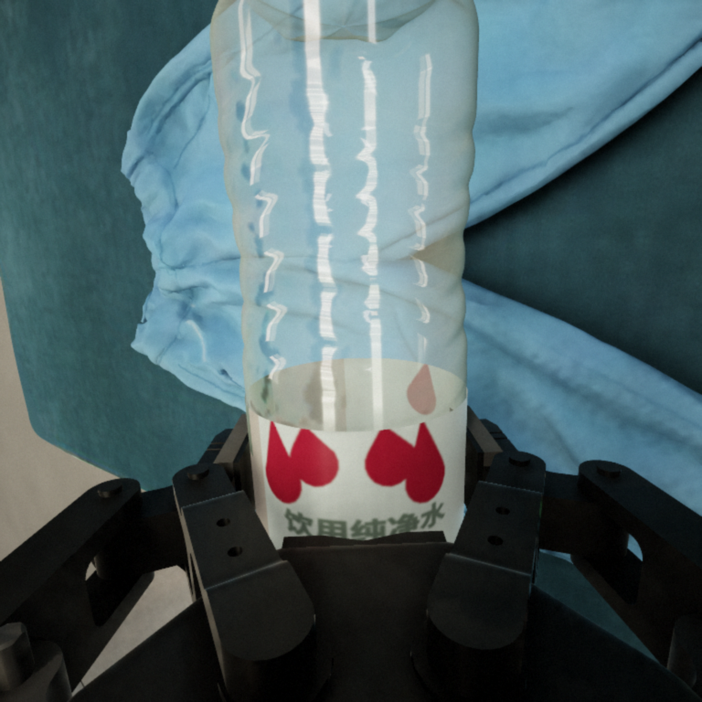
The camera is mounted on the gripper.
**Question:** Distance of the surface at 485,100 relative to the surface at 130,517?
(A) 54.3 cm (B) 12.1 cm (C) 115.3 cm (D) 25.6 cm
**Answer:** D

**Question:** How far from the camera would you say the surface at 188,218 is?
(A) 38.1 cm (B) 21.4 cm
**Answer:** A

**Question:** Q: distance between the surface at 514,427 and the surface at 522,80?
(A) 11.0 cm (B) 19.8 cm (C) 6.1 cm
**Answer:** B

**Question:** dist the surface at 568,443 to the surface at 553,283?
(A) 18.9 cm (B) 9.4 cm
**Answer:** B

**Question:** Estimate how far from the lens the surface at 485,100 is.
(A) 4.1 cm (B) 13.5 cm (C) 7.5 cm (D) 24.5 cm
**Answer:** D

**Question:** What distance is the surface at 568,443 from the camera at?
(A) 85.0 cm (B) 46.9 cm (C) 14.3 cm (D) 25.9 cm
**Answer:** D

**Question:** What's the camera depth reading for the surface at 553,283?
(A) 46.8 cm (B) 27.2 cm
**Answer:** B

